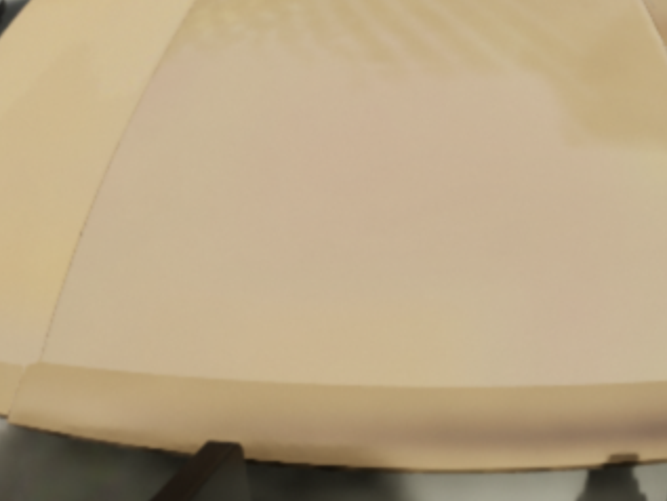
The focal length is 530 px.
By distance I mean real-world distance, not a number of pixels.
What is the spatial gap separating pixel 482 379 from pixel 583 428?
27 mm

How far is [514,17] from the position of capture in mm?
193

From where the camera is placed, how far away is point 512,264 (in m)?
0.135

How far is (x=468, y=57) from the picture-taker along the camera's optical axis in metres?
0.182

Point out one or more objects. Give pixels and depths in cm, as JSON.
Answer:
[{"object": "brown cardboard box", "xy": [468, 177], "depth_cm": 15.2}]

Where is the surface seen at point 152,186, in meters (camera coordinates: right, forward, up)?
(-0.061, 0.173, 0.021)

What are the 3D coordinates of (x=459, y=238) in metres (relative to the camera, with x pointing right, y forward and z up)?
(0.034, 0.142, 0.003)

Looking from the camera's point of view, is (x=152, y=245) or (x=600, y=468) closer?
(x=600, y=468)

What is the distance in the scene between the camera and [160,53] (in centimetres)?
21.7

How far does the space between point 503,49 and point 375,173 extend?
0.076m

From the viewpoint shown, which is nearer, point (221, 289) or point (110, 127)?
point (221, 289)

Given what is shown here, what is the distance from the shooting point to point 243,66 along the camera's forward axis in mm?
200

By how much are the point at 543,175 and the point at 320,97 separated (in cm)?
8.1

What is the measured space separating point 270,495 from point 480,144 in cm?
11.7

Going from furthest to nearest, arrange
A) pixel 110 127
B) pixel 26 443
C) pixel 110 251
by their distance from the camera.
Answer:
pixel 110 127, pixel 110 251, pixel 26 443

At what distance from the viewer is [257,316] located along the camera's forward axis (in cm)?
14.0

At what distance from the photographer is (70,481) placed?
12.4cm

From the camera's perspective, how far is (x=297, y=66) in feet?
0.636
